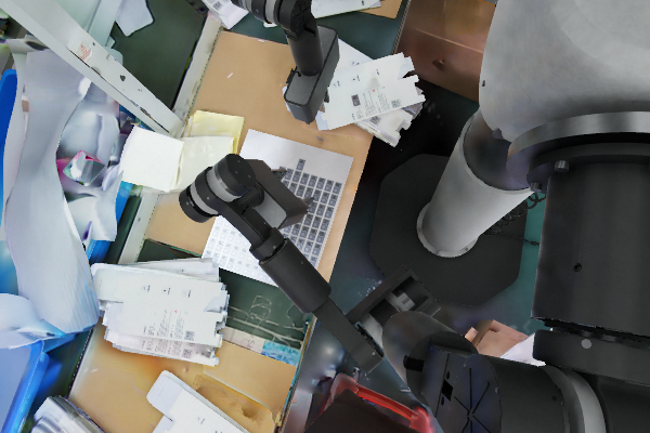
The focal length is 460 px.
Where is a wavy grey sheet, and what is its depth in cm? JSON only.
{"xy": [29, 237], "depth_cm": 86.9}
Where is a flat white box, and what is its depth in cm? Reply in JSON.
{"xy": [381, 95], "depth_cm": 96.6}
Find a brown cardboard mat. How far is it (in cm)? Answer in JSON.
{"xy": [245, 65], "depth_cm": 104.6}
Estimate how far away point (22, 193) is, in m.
0.894
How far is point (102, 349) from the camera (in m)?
0.961
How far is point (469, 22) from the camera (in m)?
1.348
